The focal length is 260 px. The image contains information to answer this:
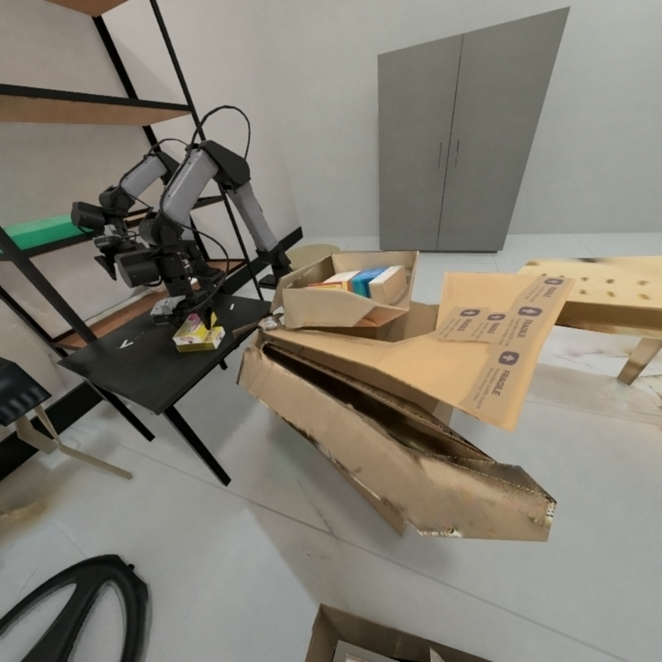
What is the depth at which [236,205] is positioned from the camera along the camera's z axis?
73.3 cm

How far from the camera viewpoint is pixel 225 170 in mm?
632

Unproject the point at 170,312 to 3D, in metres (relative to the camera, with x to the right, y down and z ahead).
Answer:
(-0.368, -0.042, 0.590)

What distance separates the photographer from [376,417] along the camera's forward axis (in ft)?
1.292

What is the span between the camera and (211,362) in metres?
0.666

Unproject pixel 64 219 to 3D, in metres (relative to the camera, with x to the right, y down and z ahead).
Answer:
(-0.900, -0.376, 0.870)

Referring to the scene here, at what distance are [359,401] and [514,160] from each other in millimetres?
1938

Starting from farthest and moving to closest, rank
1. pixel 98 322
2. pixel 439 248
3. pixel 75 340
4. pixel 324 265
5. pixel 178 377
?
pixel 439 248
pixel 98 322
pixel 75 340
pixel 324 265
pixel 178 377

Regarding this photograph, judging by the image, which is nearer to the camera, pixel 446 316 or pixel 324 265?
pixel 446 316

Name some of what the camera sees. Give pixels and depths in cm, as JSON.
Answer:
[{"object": "open cardboard box", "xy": [359, 313], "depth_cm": 49.6}, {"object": "brown cardboard box", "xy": [394, 451], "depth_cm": 34.7}, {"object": "beige chair", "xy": [41, 441], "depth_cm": 98.1}, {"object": "shelf rack", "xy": [73, 105], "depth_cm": 82.1}]

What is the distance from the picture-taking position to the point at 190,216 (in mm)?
1529

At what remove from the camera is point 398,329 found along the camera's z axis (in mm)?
655

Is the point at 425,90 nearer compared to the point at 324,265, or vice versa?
the point at 324,265

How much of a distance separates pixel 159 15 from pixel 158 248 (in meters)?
1.160

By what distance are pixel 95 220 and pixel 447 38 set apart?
6.218ft

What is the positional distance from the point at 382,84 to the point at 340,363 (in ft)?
6.112

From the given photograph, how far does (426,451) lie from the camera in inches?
13.33

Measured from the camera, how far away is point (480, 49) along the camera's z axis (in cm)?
135.2
